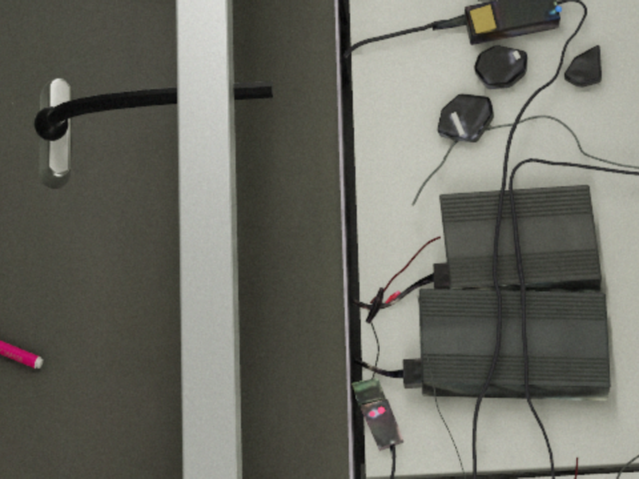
Given point column 216, row 40 and point column 20, row 172, return the one closer to the camera.
Answer:
Point column 216, row 40
What's the distance from my viewpoint to the power supply at pixel column 566, row 240 in cm?
Answer:
Roughly 314 centimeters
Find the real distance, not the image one, between the power supply at pixel column 566, row 240 and point column 216, row 40. In cm, please.
Answer:
Roughly 117 centimeters
How far into the scene is point column 503, row 358, counting from the camera in cm?
Answer:
Roughly 310 centimeters
how far point column 196, row 60 from point column 485, row 308
In cm, please.
Answer:
Roughly 114 centimeters
